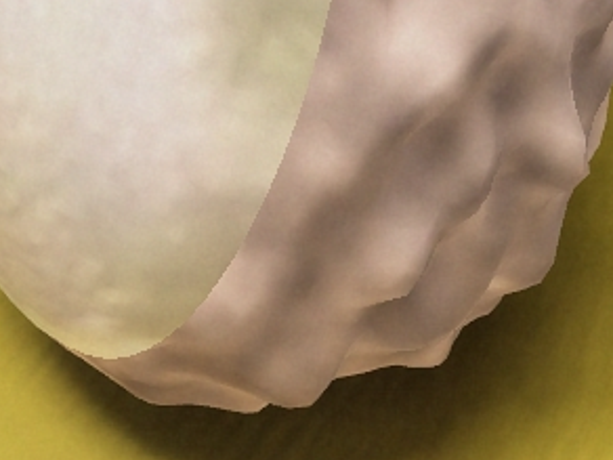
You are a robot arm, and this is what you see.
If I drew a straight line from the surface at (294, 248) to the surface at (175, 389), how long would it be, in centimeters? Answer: 3.6 cm
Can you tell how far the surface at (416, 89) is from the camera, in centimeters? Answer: 13.3 cm
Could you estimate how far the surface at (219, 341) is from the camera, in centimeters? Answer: 15.0 cm
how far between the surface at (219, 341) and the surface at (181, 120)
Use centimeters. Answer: 2.8 cm
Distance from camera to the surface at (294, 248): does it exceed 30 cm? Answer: no
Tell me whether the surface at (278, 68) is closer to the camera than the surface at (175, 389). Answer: yes
